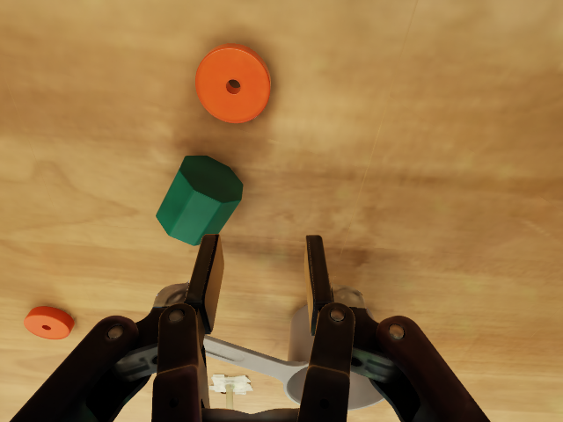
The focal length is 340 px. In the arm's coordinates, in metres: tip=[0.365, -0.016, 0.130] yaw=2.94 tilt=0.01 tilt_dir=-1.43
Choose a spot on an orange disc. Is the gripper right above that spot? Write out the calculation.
Orange disc: at (230, 106)
Where the gripper would land: (268, 170)
Error right in the picture ~ -0.018 m
Error up in the picture ~ 0.045 m
Picture right, in the arm's axes = (cos(yaw), sin(yaw)) = (cos(2.94), sin(2.94)) = (-0.980, 0.200)
Picture up, in the arm's axes = (-sin(yaw), cos(yaw)) = (-0.200, -0.980)
Move = error right * picture right + error up * picture up = -0.018 * (-0.980, 0.200) + 0.045 * (-0.200, -0.980) = (0.009, -0.048) m
Goal = tip + move = (0.365, -0.016) + (0.009, -0.048) = (0.374, -0.064) m
Length of the move = sqrt(0.009**2 + (-0.048)**2) = 0.049 m
Lined up (within 0.02 m)? 0.049 >= 0.02, so no
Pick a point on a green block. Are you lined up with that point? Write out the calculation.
Green block: at (196, 198)
Where the gripper would land: (268, 170)
Error right in the picture ~ -0.036 m
Error up in the picture ~ 0.006 m (measured parallel to the ground, though from here the point appears below the landing spot)
Picture right, in the arm's axes = (cos(yaw), sin(yaw)) = (cos(2.94), sin(2.94)) = (-0.980, 0.200)
Picture up, in the arm's axes = (-sin(yaw), cos(yaw)) = (-0.200, -0.980)
Move = error right * picture right + error up * picture up = -0.036 * (-0.980, 0.200) + 0.006 * (-0.200, -0.980) = (0.034, -0.013) m
Goal = tip + move = (0.365, -0.016) + (0.034, -0.013) = (0.399, -0.029) m
Length of the move = sqrt(0.034**2 + (-0.013)**2) = 0.036 m
Lined up (within 0.02 m)? 0.036 >= 0.02, so no
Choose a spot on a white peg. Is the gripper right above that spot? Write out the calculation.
White peg: at (237, 383)
Where the gripper would land: (268, 170)
Error right in the picture ~ -0.038 m
Error up in the picture ~ -0.268 m
Picture right, in the arm's axes = (cos(yaw), sin(yaw)) = (cos(2.94), sin(2.94)) = (-0.980, 0.200)
Picture up, in the arm's axes = (-sin(yaw), cos(yaw)) = (-0.200, -0.980)
Move = error right * picture right + error up * picture up = -0.038 * (-0.980, 0.200) + (-0.268) * (-0.200, -0.980) = (0.091, 0.255) m
Goal = tip + move = (0.365, -0.016) + (0.091, 0.255) = (0.456, 0.239) m
Length of the move = sqrt(0.091**2 + 0.255**2) = 0.271 m
Lined up (within 0.02 m)? 0.271 >= 0.02, so no
